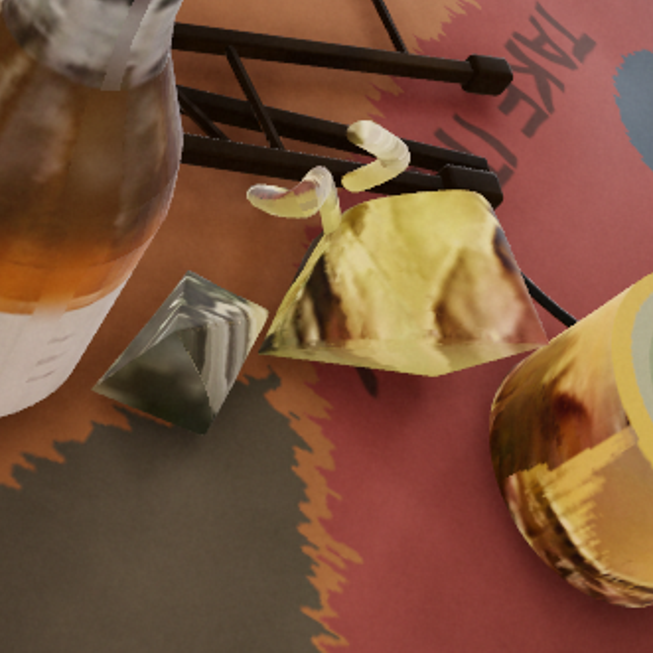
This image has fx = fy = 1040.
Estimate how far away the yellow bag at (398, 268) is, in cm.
26.3
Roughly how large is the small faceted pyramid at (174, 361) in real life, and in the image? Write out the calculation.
Real span ≈ 3.4 cm
Opposite edges: (148, 413), (215, 284)
Span in the image = √((215 − 148)² + (413 − 284)²) = 145 px
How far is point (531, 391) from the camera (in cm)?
26.7
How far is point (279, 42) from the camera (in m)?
0.298
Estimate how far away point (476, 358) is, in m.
0.252
